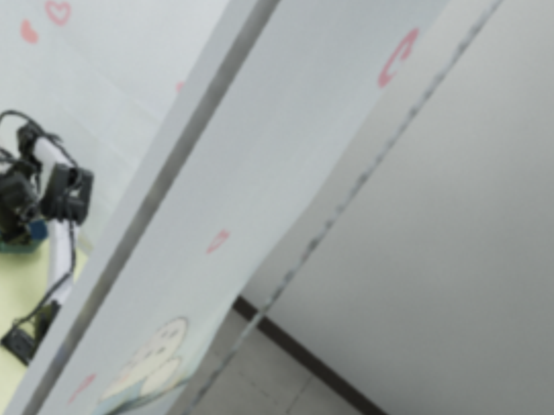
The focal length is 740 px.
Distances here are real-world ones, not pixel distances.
As the crow flies, pixel x=268, y=391 to pixel x=317, y=262 is 0.63 metres.
Pixel x=268, y=391 is at a depth of 3.26 metres.
The picture puts pixel x=317, y=262 at a depth of 3.43 metres.
The range from the camera to pixel x=393, y=258 is 3.31 metres.
